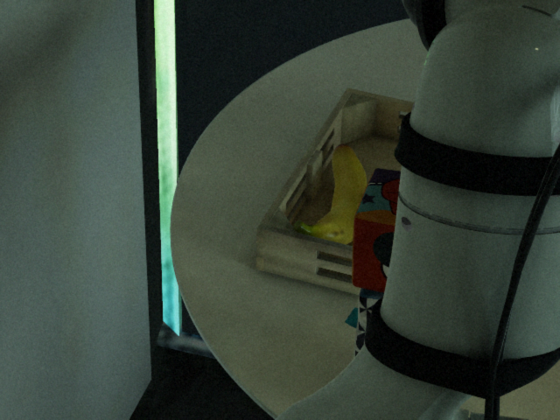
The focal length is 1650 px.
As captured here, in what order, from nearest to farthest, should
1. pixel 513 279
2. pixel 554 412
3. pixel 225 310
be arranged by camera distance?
pixel 513 279 → pixel 554 412 → pixel 225 310

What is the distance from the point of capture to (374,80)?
77.73 inches

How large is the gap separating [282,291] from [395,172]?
0.28 m

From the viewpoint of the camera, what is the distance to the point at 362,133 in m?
1.86

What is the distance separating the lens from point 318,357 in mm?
1577

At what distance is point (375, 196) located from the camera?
1.39 m

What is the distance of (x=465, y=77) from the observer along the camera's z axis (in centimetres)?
88.2

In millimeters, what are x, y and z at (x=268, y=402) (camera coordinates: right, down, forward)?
(-11, 179, 1526)

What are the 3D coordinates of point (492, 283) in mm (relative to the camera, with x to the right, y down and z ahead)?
(116, 40, 901)

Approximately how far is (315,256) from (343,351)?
109mm

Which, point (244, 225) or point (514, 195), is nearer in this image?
point (514, 195)

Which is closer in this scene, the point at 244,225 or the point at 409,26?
the point at 244,225

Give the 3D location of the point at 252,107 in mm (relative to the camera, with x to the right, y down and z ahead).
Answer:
(-32, -120, 1924)

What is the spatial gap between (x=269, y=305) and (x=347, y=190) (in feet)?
0.55

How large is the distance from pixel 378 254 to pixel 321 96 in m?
0.59

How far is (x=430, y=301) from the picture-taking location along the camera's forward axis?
91.7 centimetres

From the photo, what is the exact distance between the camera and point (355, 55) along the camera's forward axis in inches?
79.53

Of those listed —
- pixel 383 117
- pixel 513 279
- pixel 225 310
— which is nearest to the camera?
pixel 513 279

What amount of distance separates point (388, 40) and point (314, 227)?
47.0 cm

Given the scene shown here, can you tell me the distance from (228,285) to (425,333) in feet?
2.46

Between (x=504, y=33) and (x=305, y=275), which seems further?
(x=305, y=275)

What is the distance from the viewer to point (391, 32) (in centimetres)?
206.5

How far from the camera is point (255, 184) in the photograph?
1.80 m
